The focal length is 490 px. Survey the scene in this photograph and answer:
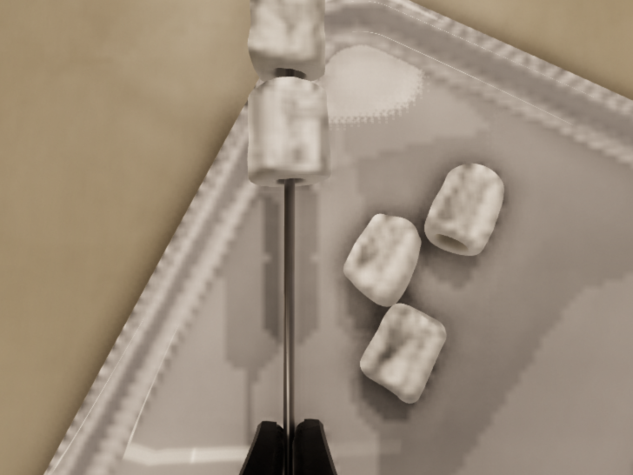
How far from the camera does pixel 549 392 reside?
169 millimetres

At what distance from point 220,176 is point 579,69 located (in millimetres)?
142

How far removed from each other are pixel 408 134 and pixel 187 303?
9.9cm

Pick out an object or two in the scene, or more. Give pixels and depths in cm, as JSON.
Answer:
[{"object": "white hollow cylinder", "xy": [289, 107], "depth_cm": 10.8}]

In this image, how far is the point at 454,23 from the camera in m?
0.171

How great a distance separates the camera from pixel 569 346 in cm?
17.1

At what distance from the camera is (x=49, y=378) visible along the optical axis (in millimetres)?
175

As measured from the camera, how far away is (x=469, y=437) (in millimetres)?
167

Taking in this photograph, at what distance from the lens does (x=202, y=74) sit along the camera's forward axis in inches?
7.25

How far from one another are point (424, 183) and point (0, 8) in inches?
7.12

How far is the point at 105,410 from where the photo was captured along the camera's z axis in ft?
0.536

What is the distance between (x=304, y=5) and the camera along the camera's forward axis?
112mm

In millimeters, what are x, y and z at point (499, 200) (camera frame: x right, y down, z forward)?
(58, -12, 157)

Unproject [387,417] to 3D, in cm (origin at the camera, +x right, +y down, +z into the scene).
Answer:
(2.3, 5.9, 16.7)

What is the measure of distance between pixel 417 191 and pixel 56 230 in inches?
5.25

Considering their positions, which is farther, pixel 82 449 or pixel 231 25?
pixel 231 25
